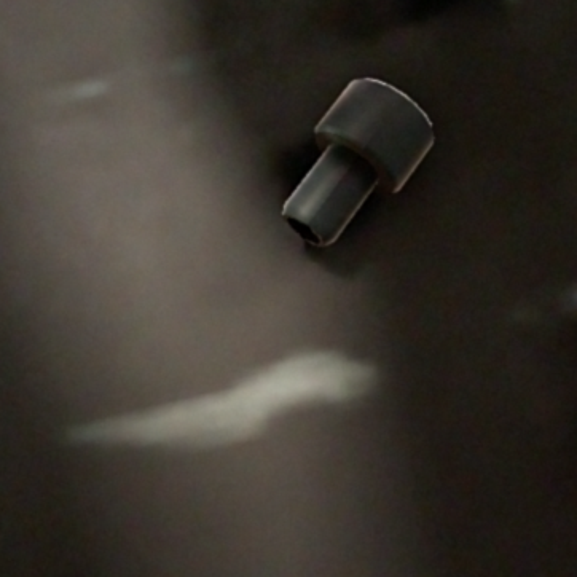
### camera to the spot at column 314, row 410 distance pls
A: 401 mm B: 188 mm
B

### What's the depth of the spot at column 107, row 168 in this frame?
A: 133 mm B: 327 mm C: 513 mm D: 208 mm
D

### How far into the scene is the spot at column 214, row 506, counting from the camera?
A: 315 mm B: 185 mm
B

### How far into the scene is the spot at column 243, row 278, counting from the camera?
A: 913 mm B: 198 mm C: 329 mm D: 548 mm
B

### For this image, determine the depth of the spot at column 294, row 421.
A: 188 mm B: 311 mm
A

